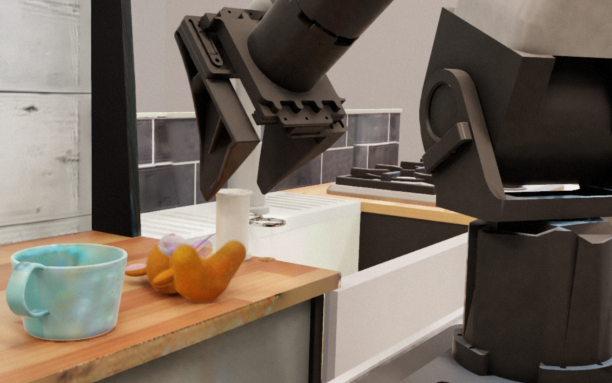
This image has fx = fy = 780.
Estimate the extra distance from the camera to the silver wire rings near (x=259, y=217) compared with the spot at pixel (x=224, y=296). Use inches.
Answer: 10.7 in.
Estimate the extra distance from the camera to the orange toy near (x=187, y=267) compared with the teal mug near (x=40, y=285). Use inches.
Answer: 2.6 in.
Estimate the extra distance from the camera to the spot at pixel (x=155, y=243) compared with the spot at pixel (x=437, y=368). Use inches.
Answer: 12.6 in.
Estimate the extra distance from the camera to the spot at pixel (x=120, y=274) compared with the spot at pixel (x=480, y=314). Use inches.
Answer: 3.5 in.
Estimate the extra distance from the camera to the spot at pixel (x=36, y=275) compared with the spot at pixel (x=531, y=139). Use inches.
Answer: 3.1 in.
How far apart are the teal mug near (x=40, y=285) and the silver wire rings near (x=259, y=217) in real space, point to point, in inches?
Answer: Around 15.2 in.
